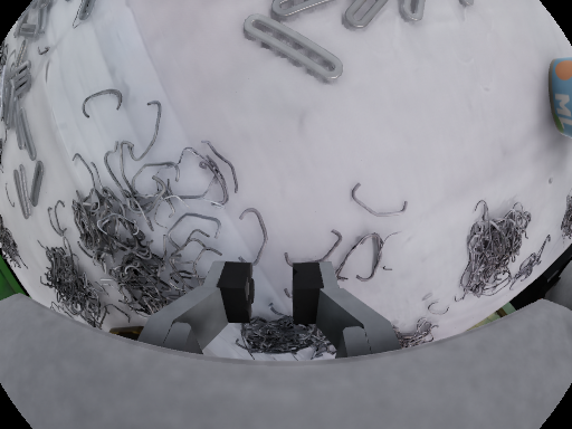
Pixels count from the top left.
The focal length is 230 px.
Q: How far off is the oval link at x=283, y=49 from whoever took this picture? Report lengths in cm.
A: 9.5 cm.
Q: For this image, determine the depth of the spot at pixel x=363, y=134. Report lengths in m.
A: 0.117 m.
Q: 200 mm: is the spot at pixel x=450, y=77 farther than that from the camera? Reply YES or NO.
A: NO.
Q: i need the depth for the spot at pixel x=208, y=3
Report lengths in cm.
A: 8.5 cm.
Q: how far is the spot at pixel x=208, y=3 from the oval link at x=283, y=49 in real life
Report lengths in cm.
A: 5.6 cm.
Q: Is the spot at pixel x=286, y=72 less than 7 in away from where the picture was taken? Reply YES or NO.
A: YES.
